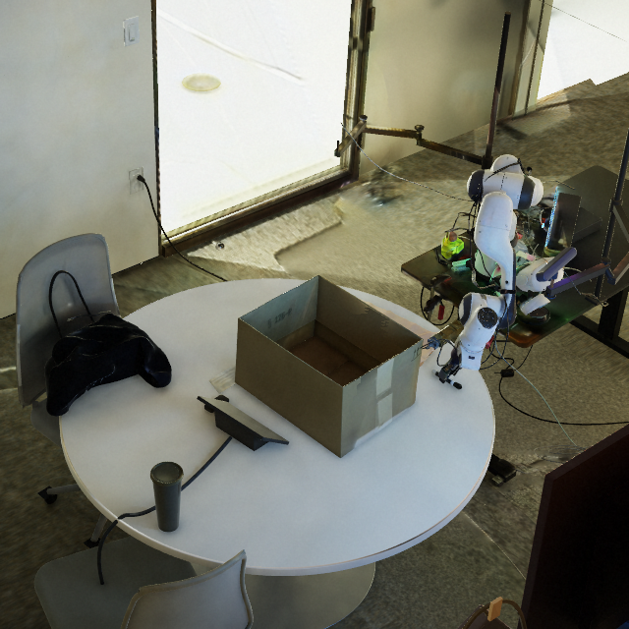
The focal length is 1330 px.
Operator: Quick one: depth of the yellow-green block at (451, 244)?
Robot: 4.87 meters
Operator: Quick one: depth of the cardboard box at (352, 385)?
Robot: 3.95 meters
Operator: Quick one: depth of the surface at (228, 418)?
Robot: 4.04 meters
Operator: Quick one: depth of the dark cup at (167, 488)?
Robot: 3.67 meters
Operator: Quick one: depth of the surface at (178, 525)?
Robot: 3.80 meters
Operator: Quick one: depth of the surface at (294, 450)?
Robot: 4.08 meters
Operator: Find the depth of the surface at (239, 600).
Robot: 3.69 meters
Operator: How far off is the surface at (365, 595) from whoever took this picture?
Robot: 4.56 meters
